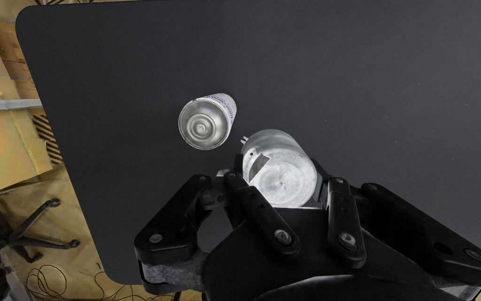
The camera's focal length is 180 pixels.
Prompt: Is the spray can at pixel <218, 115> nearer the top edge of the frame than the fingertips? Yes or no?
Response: Yes

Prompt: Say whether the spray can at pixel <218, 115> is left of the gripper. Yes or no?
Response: Yes

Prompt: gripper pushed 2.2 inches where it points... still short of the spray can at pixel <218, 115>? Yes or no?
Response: No

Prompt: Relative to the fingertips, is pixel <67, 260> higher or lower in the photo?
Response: Lower

